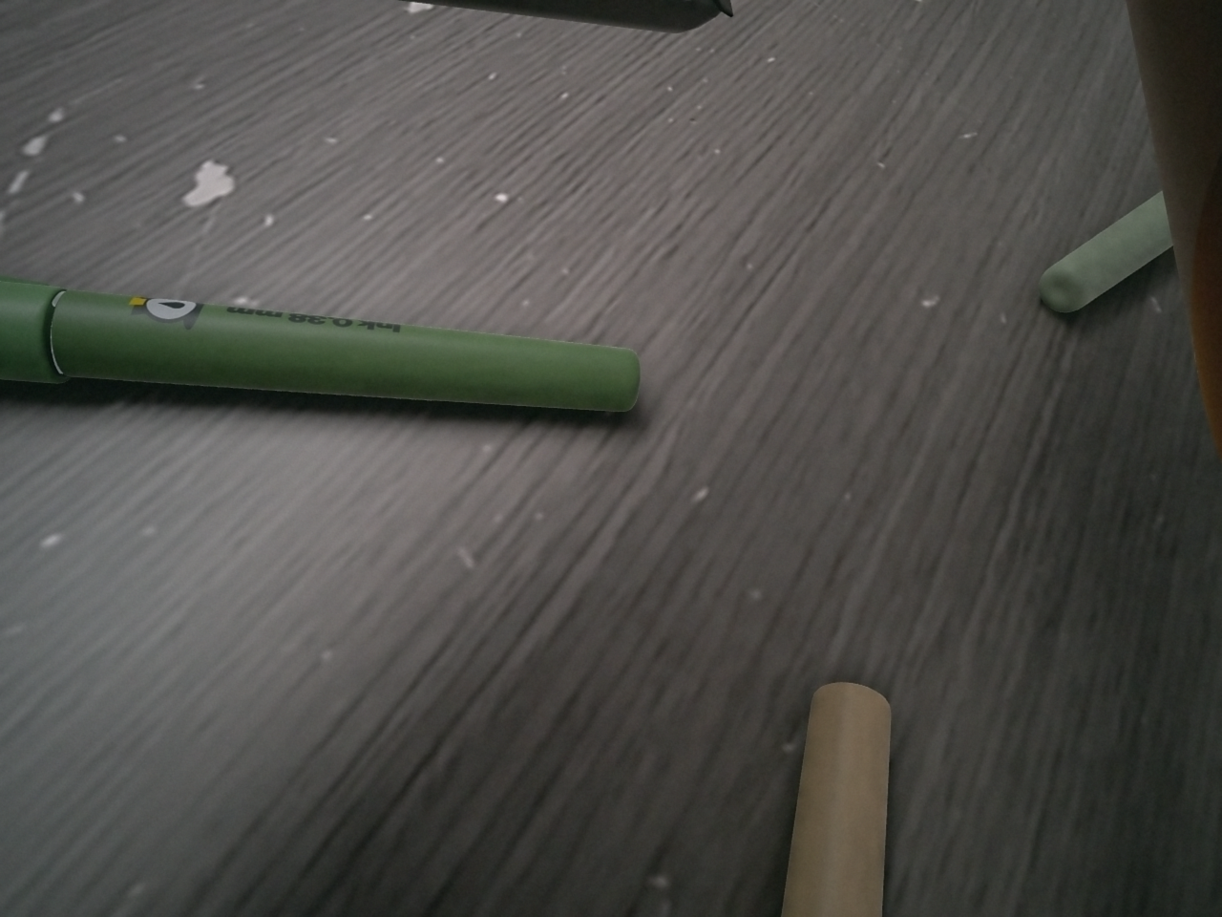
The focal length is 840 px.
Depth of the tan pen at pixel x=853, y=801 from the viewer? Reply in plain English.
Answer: Approximately 3.8in.
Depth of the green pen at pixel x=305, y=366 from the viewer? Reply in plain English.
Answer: Approximately 4.6in.
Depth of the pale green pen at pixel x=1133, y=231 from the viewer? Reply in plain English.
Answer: Approximately 6.7in.
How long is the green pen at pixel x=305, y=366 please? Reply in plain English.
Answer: That's around 3.1in.
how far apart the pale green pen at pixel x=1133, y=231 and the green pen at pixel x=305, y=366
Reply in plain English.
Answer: Straight line: 6.3in.
